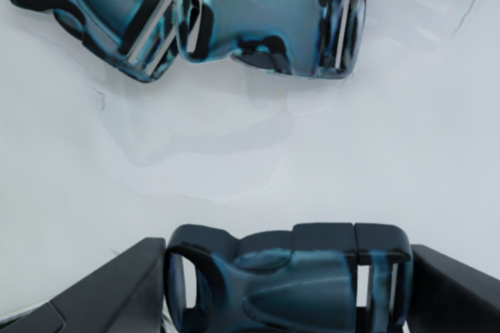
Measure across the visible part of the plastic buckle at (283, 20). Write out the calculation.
Physical span ≈ 4.8 cm
Edges: (176, 6), (363, 32)
Apparent span = sqrt((363 - 176)^2 + (32 - 6)^2) = 189 px
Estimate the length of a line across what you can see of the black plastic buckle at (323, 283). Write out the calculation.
Physical span ≈ 4.6 cm
Edges: (163, 283), (412, 283)
Apparent span = 412 - 163 = 249 px
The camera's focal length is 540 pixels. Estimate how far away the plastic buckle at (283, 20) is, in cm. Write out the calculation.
Depth = focal length * physical span / apparent span = 540 * 4.8 / 189 = 13.7 cm
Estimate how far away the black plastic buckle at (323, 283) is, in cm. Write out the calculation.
Depth = focal length * physical span / apparent span = 540 * 4.6 / 249 = 10.0 cm
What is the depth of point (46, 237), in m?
0.153
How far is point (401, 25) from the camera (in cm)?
14.9
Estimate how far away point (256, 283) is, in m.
0.097
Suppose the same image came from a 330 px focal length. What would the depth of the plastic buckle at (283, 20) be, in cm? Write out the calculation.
Depth = focal length * physical span / apparent span = 330 * 4.8 / 189 = 8.4 cm
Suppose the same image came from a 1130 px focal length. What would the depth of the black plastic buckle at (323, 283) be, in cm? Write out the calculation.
Depth = focal length * physical span / apparent span = 1130 * 4.6 / 249 = 20.9 cm
